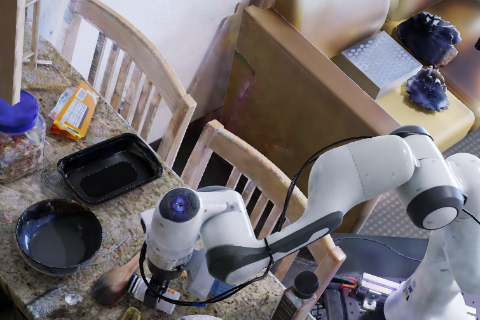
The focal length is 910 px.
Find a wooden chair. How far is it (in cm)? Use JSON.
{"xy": [269, 187], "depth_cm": 215.8}
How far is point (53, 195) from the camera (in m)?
2.043
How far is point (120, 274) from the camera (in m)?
1.948
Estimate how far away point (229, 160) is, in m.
2.198
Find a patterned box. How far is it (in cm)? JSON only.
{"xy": [388, 58], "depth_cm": 328.8}
